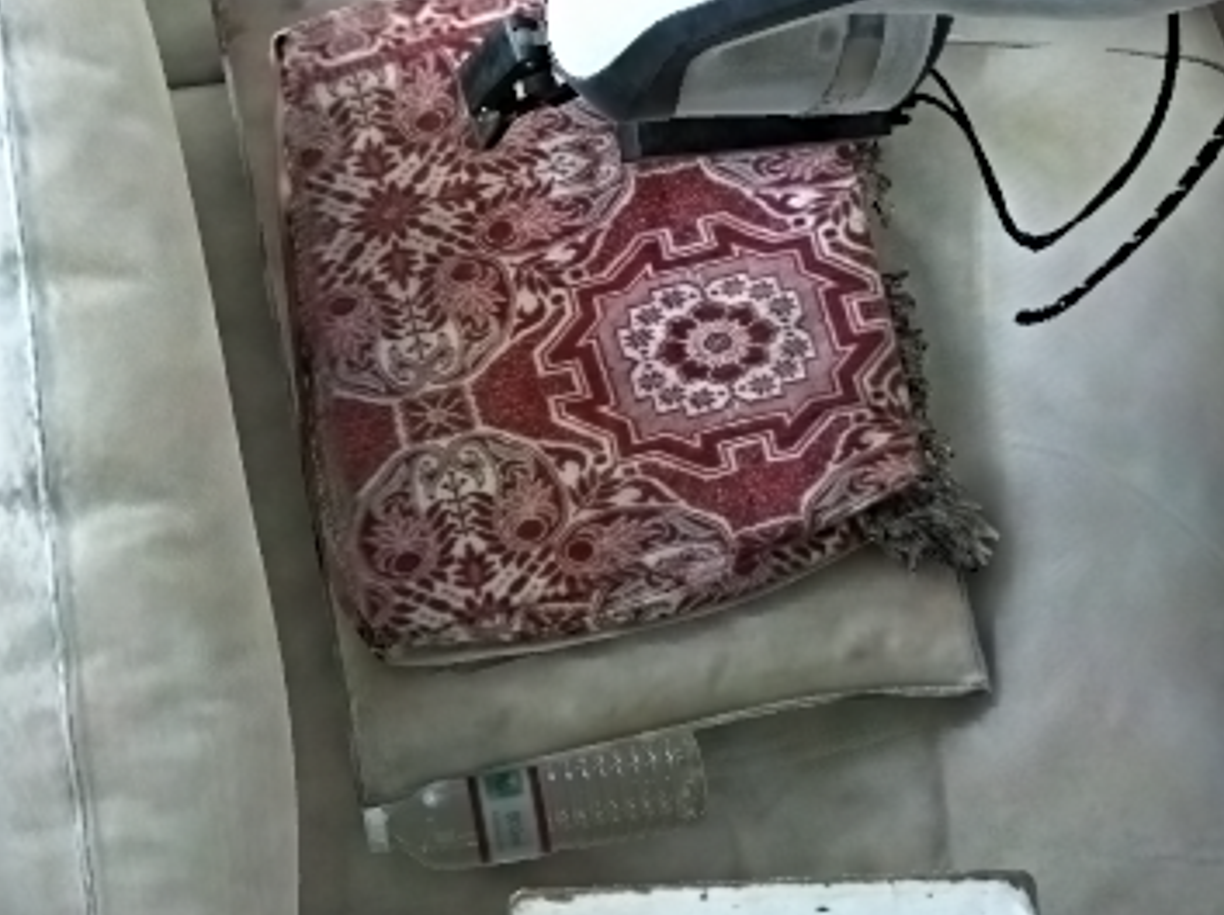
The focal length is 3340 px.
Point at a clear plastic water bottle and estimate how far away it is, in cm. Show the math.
Location: (577, 791)
Edge pixels: (388, 840), (703, 777)
Apparent size = √((703 − 388)² + (840 − 777)²) = 321 px
True size ≈ 18.9 cm
Depth = focal length × true size / apparent size = 3340 × 18.9 / 321 = 196.7 cm
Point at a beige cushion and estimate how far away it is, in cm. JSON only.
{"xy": [650, 687], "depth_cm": 195.2}
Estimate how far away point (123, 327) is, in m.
1.769
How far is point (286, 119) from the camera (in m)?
2.012
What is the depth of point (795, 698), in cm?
196.1
